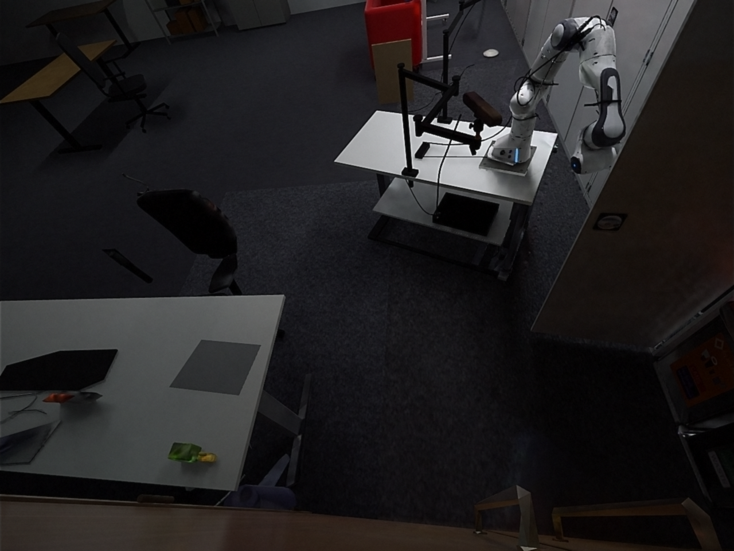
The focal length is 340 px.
What margin of depth does the flat black box at pixel (471, 218) have over the office chair at pixel (229, 224)?
0.31m.

Compared with the surface at (421, 327), is the surface at (429, 127) closer to the camera?
Yes.

At what distance from the camera does the surface at (352, 385) appear?
2.07m.

Out of the surface at (483, 101) and the surface at (522, 89), which is closer in?
The surface at (483, 101).

